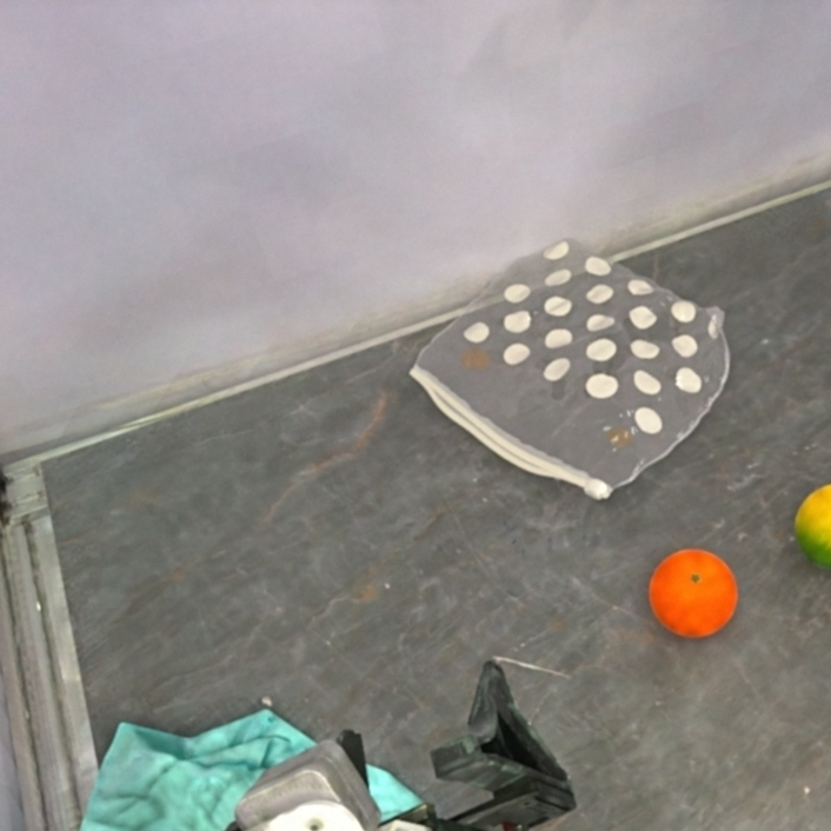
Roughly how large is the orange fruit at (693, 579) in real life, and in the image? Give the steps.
Real size ≈ 7.5 cm
Endpoints: (693, 549), (693, 636)
Size in pixels = 636 − 549 = 87 px
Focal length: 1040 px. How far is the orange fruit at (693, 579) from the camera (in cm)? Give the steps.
Depth = focal length × real size ÷ size in pixels = 1040 × 7.5 ÷ 87 = 89.7 cm
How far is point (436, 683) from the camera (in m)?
0.924
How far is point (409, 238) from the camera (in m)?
1.072
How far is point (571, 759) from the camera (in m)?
0.886
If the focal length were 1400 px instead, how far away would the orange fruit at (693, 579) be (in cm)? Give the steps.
Depth = focal length × real size ÷ size in pixels = 1400 × 7.5 ÷ 87 = 120.7 cm
